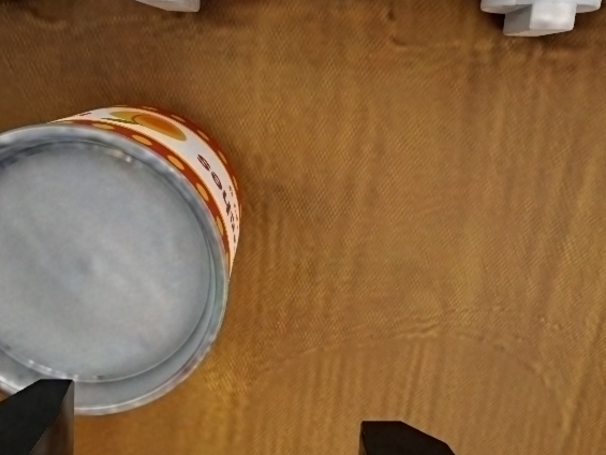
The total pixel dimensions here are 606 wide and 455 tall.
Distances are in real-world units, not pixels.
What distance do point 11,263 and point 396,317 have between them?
11.7cm

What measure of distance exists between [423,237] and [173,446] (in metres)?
0.113

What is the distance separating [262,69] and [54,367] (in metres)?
0.097

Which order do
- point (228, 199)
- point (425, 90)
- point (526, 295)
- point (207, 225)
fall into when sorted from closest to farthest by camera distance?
point (207, 225) → point (228, 199) → point (425, 90) → point (526, 295)

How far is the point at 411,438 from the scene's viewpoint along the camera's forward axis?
8.2 cm

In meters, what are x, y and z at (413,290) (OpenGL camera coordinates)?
(0.036, -0.020, -0.183)

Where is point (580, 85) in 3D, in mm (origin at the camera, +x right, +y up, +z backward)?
(82, 42, -165)

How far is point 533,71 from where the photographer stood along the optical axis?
0.164m

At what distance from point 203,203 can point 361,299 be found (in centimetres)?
8.5

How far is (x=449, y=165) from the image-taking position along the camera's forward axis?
0.561 ft

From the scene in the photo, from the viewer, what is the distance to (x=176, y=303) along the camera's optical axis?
0.127 metres

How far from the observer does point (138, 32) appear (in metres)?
0.156

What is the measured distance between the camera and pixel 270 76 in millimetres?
161

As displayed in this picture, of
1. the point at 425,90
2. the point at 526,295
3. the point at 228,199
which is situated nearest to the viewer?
the point at 228,199

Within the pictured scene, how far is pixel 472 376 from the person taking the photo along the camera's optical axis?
19.3 centimetres

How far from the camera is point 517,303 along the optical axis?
18.5cm

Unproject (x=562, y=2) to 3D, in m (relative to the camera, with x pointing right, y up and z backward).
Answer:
(0.060, 0.052, -0.129)

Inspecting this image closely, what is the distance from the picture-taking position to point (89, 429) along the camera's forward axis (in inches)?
7.61

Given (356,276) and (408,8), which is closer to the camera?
(408,8)

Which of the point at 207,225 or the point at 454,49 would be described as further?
the point at 454,49

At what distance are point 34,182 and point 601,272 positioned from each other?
169 millimetres

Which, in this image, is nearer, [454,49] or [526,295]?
[454,49]
